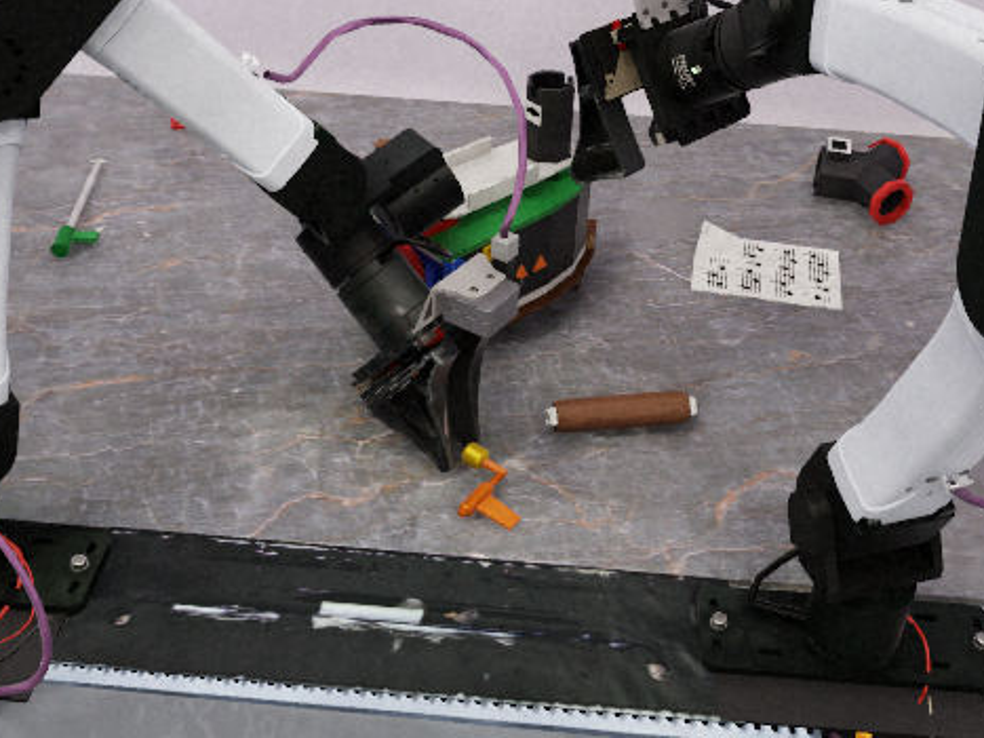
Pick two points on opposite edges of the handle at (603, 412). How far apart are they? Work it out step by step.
Real size ~ 12.1 cm
Edges: (546, 417), (694, 406)
Apparent size = sqrt((694 - 546)**2 + (417 - 406)**2) = 148 px
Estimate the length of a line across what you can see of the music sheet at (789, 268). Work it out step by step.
Real size ~ 14.0 cm
Edges: (695, 255), (840, 276)
Apparent size = sqrt((840 - 695)**2 + (276 - 255)**2) = 147 px
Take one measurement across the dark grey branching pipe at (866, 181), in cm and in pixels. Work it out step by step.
Real size ~ 9.2 cm
Edges: (813, 181), (906, 181)
Apparent size = 906 - 813 = 93 px
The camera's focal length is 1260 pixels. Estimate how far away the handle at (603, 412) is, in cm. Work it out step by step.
Depth = focal length * real size / apparent size = 1260 * 12.1 / 148 = 103.0 cm
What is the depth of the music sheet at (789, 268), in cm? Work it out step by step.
Depth = focal length * real size / apparent size = 1260 * 14.0 / 147 = 120.0 cm
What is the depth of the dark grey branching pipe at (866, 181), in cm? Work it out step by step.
Depth = focal length * real size / apparent size = 1260 * 9.2 / 93 = 124.6 cm
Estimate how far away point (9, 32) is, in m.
0.658
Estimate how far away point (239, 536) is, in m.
0.903
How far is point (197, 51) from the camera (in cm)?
75.4
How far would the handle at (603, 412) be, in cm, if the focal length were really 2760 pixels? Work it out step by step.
Depth = focal length * real size / apparent size = 2760 * 12.1 / 148 = 225.6 cm
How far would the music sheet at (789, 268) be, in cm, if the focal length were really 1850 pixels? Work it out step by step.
Depth = focal length * real size / apparent size = 1850 * 14.0 / 147 = 176.2 cm
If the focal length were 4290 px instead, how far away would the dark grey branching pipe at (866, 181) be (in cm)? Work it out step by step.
Depth = focal length * real size / apparent size = 4290 * 9.2 / 93 = 424.4 cm
